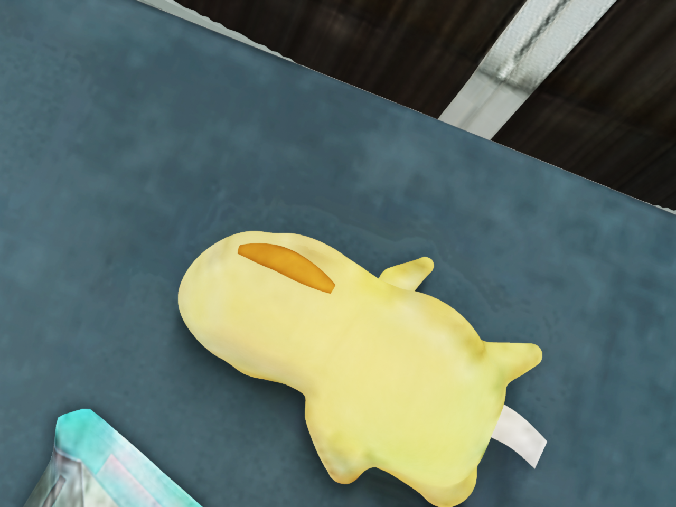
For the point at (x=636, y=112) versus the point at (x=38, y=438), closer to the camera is the point at (x=38, y=438).
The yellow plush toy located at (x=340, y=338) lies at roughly 59 cm from the camera.
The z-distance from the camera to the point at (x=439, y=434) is 58 cm.
